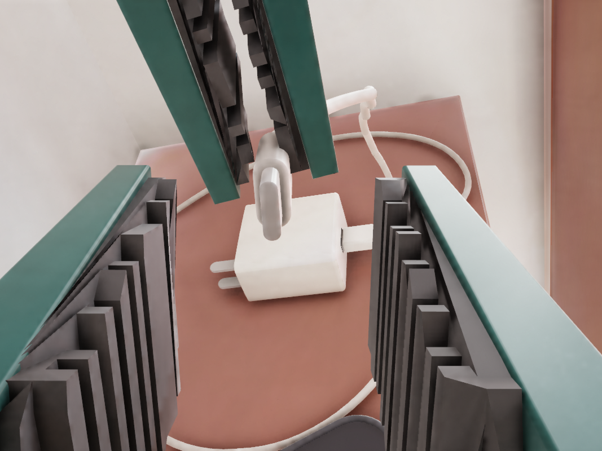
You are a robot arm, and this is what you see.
How far away from the viewer does the white charging cable plug at (x=364, y=234) sit? 342 mm
In this photo, does the charging cable small plug at (x=276, y=190) lie less than 200 mm from the point the shot was taken from? Write 1 for yes and 0 for no. 1
how far away is the white charging cable plug at (x=364, y=234) from the white charger plug at (x=319, y=229) 24 mm
distance camera the white charger plug at (x=319, y=229) 336 mm
Please report the distance between the lens and the spot at pixel (x=247, y=317). 344 mm
